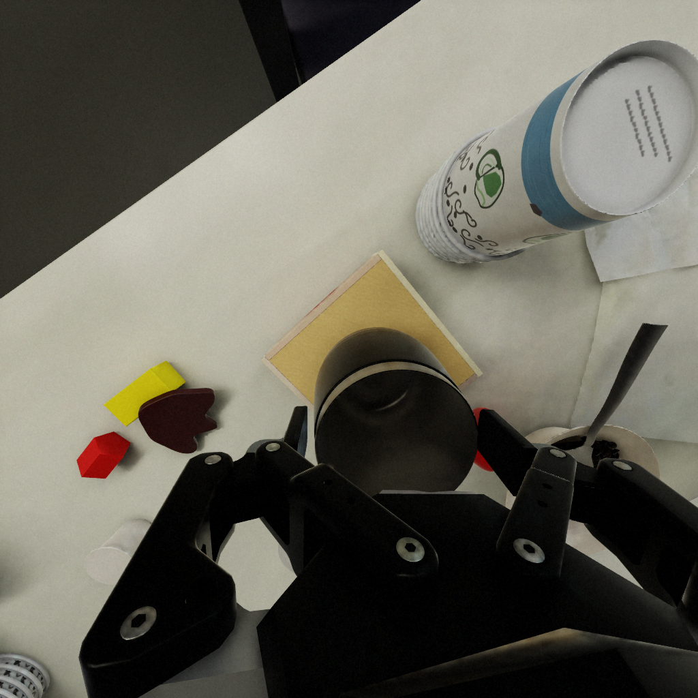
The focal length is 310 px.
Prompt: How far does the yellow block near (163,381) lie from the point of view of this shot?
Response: Approximately 28.4 cm

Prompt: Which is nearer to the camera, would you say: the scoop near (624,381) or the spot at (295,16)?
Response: The scoop near (624,381)

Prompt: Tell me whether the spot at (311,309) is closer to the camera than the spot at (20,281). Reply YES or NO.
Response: YES

